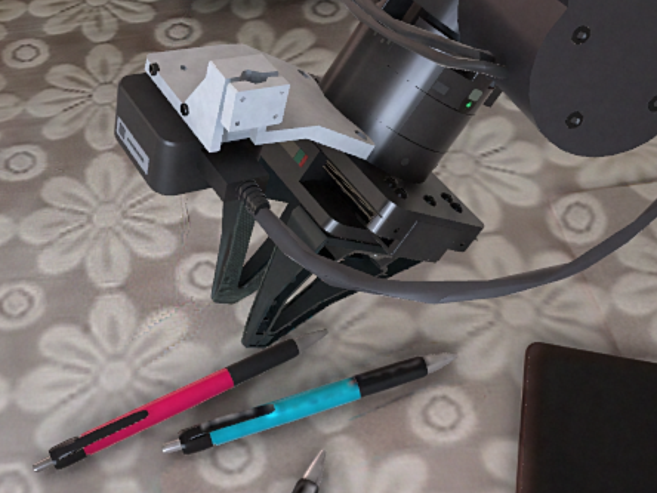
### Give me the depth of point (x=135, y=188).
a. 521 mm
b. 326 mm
a.

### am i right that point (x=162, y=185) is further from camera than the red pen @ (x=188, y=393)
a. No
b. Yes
a.

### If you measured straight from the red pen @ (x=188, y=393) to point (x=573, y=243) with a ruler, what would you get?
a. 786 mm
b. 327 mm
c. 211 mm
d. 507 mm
c.

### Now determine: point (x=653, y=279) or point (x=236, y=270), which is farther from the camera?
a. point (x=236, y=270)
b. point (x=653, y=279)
b.

